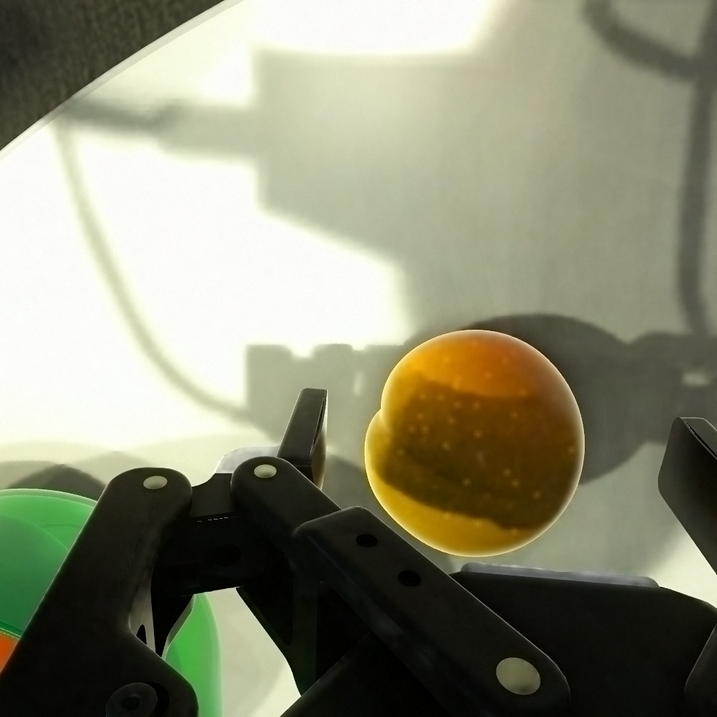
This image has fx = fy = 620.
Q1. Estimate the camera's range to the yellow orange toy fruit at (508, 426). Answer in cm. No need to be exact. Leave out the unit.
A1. 15

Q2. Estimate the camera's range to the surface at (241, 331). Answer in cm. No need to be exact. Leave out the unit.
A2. 19

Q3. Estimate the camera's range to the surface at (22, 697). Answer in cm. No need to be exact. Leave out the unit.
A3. 7

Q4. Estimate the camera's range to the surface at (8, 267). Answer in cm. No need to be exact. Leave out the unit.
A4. 19

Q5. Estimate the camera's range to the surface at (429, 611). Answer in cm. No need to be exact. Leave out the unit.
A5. 8

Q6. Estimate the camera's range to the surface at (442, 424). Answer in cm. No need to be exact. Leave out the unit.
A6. 15

